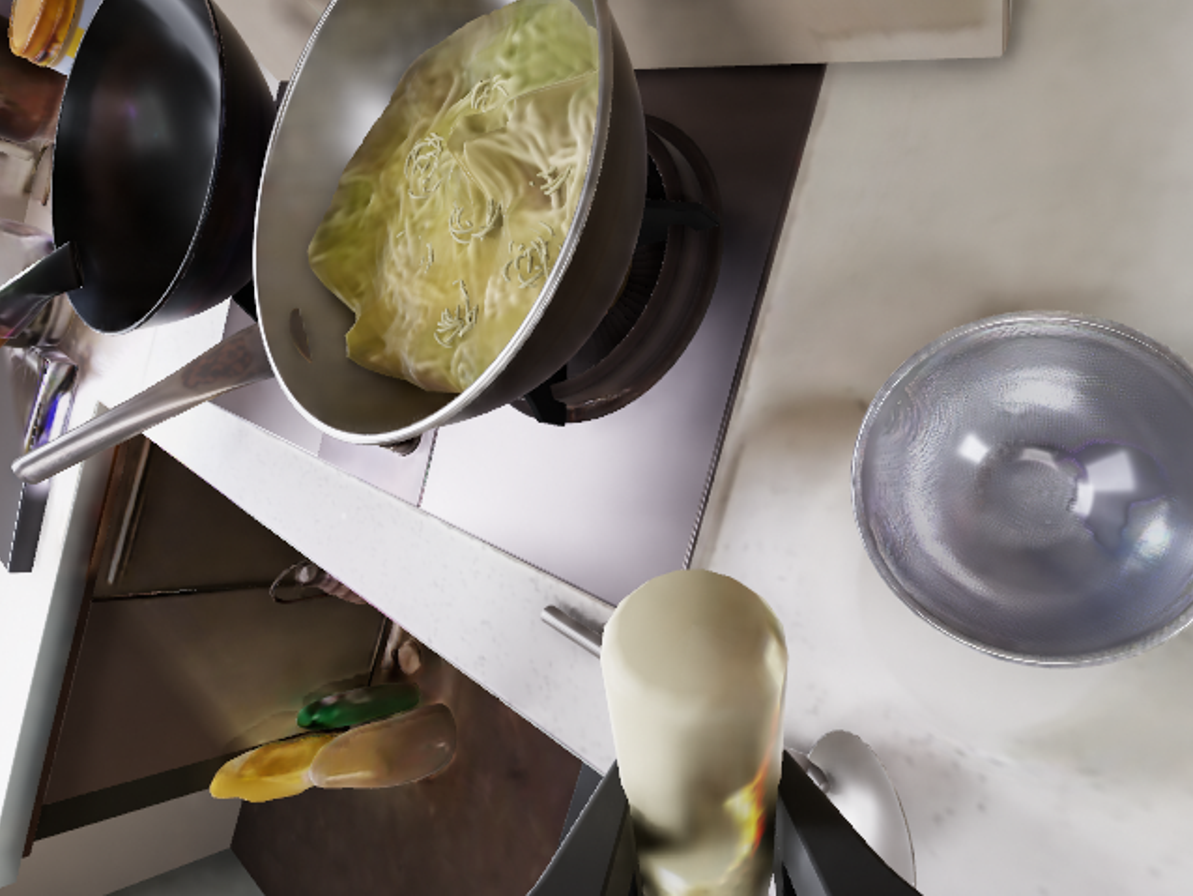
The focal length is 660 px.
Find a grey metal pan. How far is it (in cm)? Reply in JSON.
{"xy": [333, 232], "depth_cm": 46.9}
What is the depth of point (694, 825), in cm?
7.7
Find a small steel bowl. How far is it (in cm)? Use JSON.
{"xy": [995, 472], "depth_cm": 34.3}
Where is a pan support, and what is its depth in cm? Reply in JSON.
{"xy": [659, 326], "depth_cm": 43.2}
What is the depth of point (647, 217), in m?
0.41
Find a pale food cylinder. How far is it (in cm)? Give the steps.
Location: (705, 831)
Edges: (613, 732), (783, 732)
Size in pixels = 783 - 613 = 170 px
Actual size ~ 2.0 cm
Distance from the camera = focal length * actual size / size in pixels = 660 * 2.0 / 170 = 7.8 cm
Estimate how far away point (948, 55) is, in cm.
36.4
